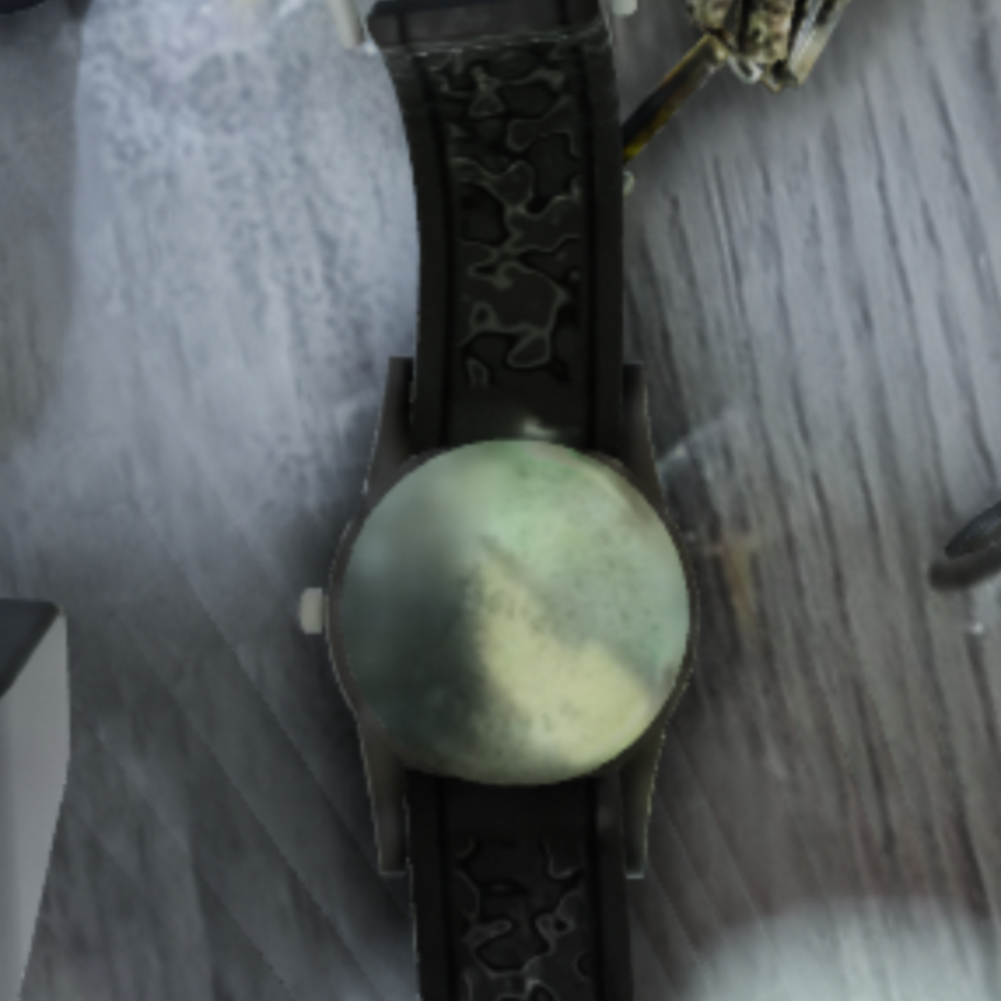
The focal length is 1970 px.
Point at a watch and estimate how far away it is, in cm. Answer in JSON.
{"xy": [470, 663], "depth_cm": 22.3}
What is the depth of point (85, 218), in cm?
24.0
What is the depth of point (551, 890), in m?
0.216
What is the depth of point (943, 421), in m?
0.246
